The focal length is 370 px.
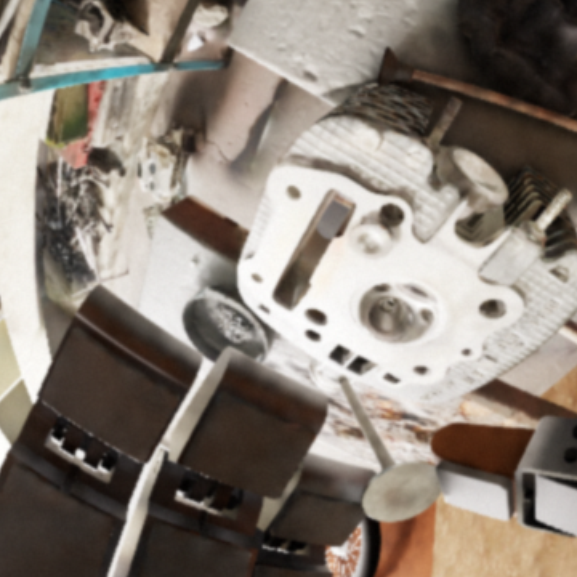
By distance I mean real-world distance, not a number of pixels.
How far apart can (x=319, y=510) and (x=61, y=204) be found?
1298 mm

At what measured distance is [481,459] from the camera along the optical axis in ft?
0.287

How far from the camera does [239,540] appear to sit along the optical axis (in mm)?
87

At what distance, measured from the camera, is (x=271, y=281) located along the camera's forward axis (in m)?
0.216

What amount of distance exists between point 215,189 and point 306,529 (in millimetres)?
969

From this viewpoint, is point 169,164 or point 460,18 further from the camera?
point 169,164

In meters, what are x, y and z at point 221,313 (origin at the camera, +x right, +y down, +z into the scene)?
(-0.059, 0.023, 0.325)

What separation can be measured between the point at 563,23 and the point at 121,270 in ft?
4.770

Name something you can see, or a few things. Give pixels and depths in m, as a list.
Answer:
- dark cloth rag (523, 8): 0.121 m
- engine valve (407, 494): 0.101 m

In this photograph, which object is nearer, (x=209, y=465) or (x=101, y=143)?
(x=209, y=465)

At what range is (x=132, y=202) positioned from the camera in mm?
1129

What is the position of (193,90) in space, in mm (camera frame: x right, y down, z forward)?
(-275, -496, 849)

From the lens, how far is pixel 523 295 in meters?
0.155

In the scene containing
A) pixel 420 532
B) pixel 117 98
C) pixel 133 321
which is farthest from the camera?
pixel 420 532

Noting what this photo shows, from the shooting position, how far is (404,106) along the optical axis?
16.0 centimetres

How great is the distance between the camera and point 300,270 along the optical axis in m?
0.252

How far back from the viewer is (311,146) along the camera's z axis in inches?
5.92

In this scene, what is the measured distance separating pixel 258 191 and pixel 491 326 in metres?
0.835
